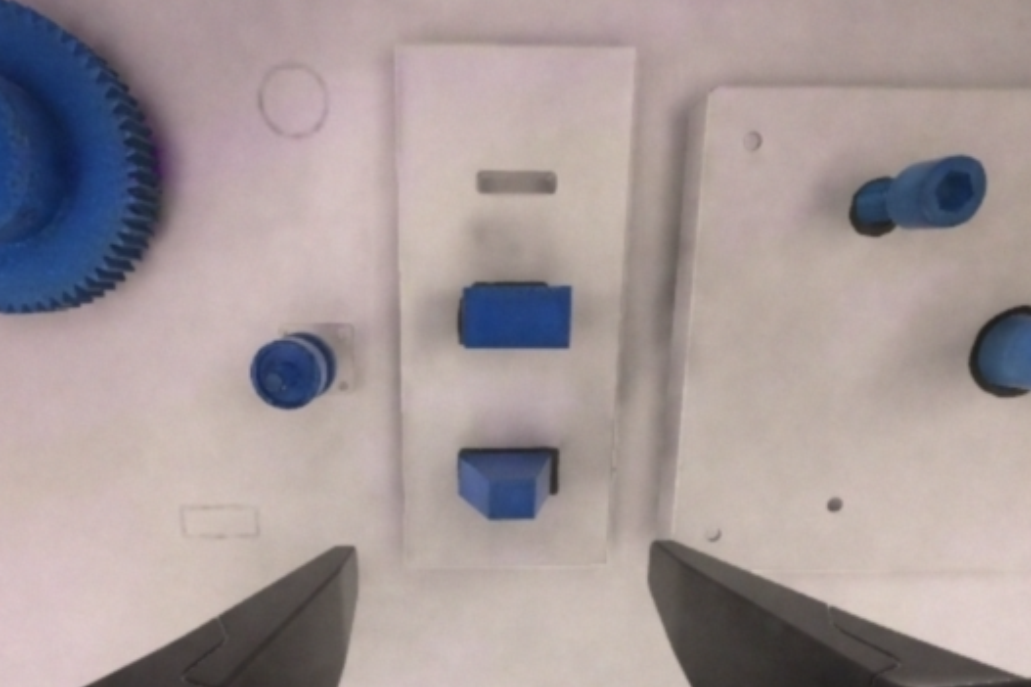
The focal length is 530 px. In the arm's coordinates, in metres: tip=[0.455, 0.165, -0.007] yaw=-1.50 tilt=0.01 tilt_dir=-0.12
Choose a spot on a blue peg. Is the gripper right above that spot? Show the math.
Blue peg: pixel (1022, 357)
Spot straight below the gripper: (495, 523)
Gap right in the image ≈ 0.113 m
Gap up in the image ≈ 0.041 m
Image right, in the arm's axes = (cos(yaw), sin(yaw)) = (cos(-1.50), sin(-1.50)) = (0.071, -0.997)
Image up, in the arm's axes = (-sin(yaw), cos(yaw)) = (0.997, 0.071)
Move = gap right · image right + gap up · image up = 0.113 · (0.071, -0.997) + 0.041 · (0.997, 0.071) = (0.049, -0.110) m
Target = tip + move = (0.455, 0.165) + (0.049, -0.110) = (0.504, 0.055) m
Length of the move = √(0.049² + (-0.110)²) = 0.120 m
Lined up (within 0.02 m)? 0.120 ≥ 0.02, so no
